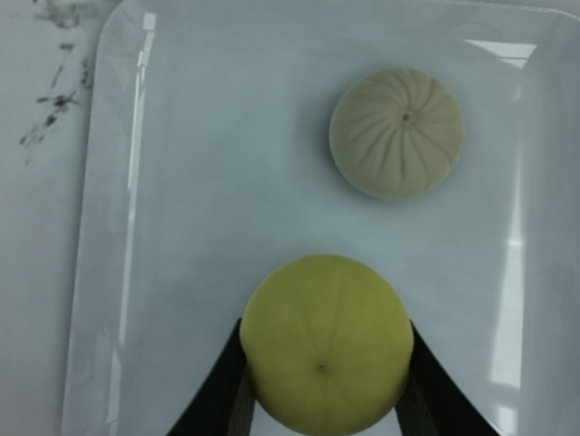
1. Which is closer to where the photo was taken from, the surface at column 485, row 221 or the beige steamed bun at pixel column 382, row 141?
The beige steamed bun at pixel column 382, row 141
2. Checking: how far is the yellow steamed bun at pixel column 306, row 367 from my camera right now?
0.089 metres
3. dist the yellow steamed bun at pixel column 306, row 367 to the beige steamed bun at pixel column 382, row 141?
0.079 metres
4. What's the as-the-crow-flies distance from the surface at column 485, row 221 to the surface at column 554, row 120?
0.058 metres
